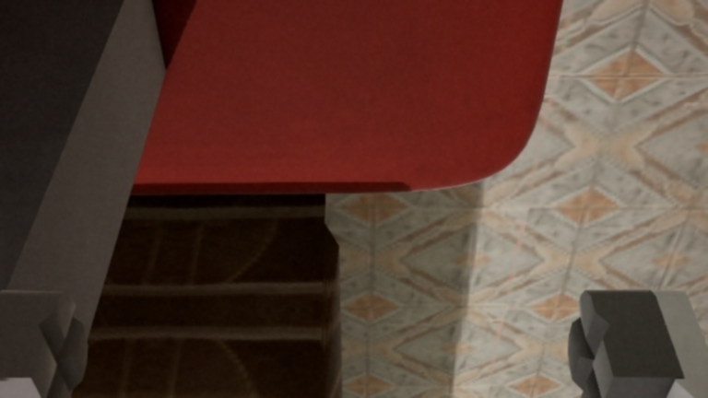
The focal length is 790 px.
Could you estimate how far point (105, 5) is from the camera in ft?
2.359

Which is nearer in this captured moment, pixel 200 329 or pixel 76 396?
pixel 76 396

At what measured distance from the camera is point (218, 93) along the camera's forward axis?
911mm

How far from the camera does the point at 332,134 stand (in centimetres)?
95.4

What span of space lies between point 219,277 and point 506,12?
1.600 feet

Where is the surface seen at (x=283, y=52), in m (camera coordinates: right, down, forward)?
(-0.078, -0.161, 0.874)

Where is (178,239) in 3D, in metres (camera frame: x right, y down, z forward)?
(-0.239, 0.055, 1.082)

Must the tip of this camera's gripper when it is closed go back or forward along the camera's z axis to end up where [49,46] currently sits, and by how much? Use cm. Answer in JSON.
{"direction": "forward", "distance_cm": 54.4}

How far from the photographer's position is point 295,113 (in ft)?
3.057

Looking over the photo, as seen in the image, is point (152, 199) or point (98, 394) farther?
point (152, 199)

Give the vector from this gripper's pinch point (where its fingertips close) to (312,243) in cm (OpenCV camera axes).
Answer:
(-5.2, 4.3, 94.8)

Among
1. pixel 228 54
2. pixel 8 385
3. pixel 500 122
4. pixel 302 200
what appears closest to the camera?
pixel 8 385

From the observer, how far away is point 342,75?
35.23 inches

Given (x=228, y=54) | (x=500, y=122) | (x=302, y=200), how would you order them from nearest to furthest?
(x=228, y=54) < (x=500, y=122) < (x=302, y=200)

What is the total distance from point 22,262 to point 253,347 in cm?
47.9

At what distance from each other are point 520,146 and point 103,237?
0.540 meters

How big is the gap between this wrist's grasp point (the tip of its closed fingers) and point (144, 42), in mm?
722

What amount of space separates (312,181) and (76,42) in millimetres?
401

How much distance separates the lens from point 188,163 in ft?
3.236

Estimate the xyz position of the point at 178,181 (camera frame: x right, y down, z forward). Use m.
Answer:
(-0.224, -0.022, 1.012)

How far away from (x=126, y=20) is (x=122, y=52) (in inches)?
1.39

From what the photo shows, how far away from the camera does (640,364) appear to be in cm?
10.8

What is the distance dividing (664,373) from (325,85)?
0.815 m

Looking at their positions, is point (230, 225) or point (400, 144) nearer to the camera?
point (400, 144)

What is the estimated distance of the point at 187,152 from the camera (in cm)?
97.3

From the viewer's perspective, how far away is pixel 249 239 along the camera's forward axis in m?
1.081

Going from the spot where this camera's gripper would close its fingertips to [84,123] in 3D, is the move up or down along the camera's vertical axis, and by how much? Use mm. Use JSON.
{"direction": "up", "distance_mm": 76}
